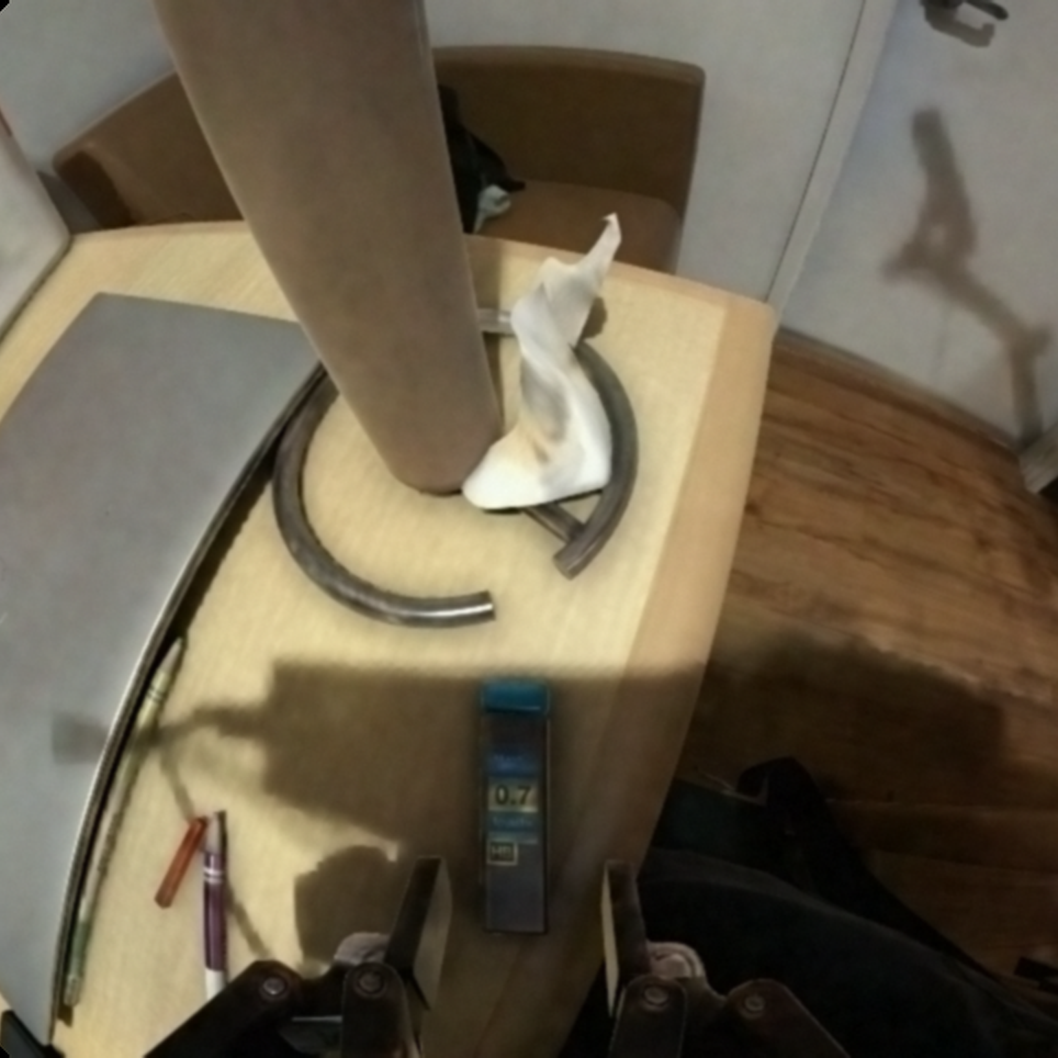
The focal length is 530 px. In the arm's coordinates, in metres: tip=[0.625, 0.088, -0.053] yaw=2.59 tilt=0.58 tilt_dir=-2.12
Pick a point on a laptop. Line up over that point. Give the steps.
Laptop: pixel (116, 482)
Going straight down, the gripper lands at: (526, 873)
Error right in the picture ≈ -0.172 m
Error up in the picture ≈ 0.117 m
Picture right, in the arm's axes = (cos(yaw), sin(yaw)) = (cos(2.59), sin(2.59)) = (-0.852, 0.524)
Picture up, in the arm's axes = (-sin(yaw), cos(yaw)) = (-0.524, -0.852)
Move = error right · picture right + error up · picture up = -0.172 · (-0.852, 0.524) + 0.117 · (-0.524, -0.852) = (0.085, -0.190) m
Target = tip + move = (0.625, 0.088) + (0.085, -0.190) = (0.710, -0.102) m
Distance to move = √(0.085² + (-0.190)²) = 0.208 m
Lined up before moving (within 0.02 m)? 0.208 ≥ 0.02, so no
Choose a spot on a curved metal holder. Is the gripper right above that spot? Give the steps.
Curved metal holder: pixel (337, 579)
Going straight down, the gripper lands at: (526, 873)
Error right in the picture ≈ -0.061 m
Error up in the picture ≈ 0.084 m
Picture right, in the arm's axes = (cos(yaw), sin(yaw)) = (cos(2.59), sin(2.59)) = (-0.852, 0.524)
Picture up, in the arm's axes = (-sin(yaw), cos(yaw)) = (-0.524, -0.852)
Move = error right · picture right + error up · picture up = -0.061 · (-0.852, 0.524) + 0.084 · (-0.524, -0.852) = (0.008, -0.104) m
Target = tip + move = (0.625, 0.088) + (0.008, -0.104) = (0.633, -0.016) m
Distance to move = √(0.008² + (-0.104)²) = 0.104 m
Lined up (within 0.02 m)? 0.104 ≥ 0.02, so no
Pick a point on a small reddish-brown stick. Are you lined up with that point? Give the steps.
Small reddish-brown stick: pixel (197, 829)
Going straight down, the gripper lands at: (526, 873)
Error right in the picture ≈ -0.110 m
Error up in the picture ≈ -0.004 m
Picture right, in the arm's axes = (cos(yaw), sin(yaw)) = (cos(2.59), sin(2.59)) = (-0.852, 0.524)
Picture up, in the arm's axes = (-sin(yaw), cos(yaw)) = (-0.524, -0.852)
Move = error right · picture right + error up · picture up = -0.110 · (-0.852, 0.524) + (-0.004) · (-0.524, -0.852) = (0.096, -0.054) m
Target = tip + move = (0.625, 0.088) + (0.096, -0.054) = (0.721, 0.034) m
Distance to move = √(0.096² + (-0.054)²) = 0.110 m
Lined up (within 0.02 m)? 0.110 ≥ 0.02, so no
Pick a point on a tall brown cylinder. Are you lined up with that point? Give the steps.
Tall brown cylinder: pixel (414, 342)
Going straight down, the gripper lands at: (526, 873)
Error right in the picture ≈ -0.023 m
Error up in the picture ≈ 0.116 m
Picture right, in the arm's axes = (cos(yaw), sin(yaw)) = (cos(2.59), sin(2.59)) = (-0.852, 0.524)
Picture up, in the arm's axes = (-sin(yaw), cos(yaw)) = (-0.524, -0.852)
Move = error right · picture right + error up · picture up = -0.023 · (-0.852, 0.524) + 0.116 · (-0.524, -0.852) = (-0.041, -0.111) m
Target = tip + move = (0.625, 0.088) + (-0.041, -0.111) = (0.584, -0.023) m
Distance to move = √((-0.041)² + (-0.111)²) = 0.118 m
Lined up (within 0.02 m)? 0.118 ≥ 0.02, so no
